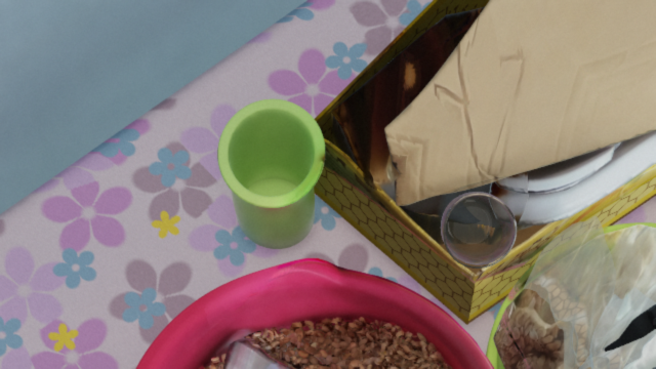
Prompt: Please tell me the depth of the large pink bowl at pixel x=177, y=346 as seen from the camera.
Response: 2.72 m

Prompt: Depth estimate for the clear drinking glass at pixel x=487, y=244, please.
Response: 2.85 m

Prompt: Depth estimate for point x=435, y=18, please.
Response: 2.96 m

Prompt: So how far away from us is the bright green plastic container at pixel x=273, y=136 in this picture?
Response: 2.90 m

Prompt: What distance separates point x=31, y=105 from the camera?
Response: 3.15 m

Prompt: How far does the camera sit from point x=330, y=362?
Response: 2.79 m

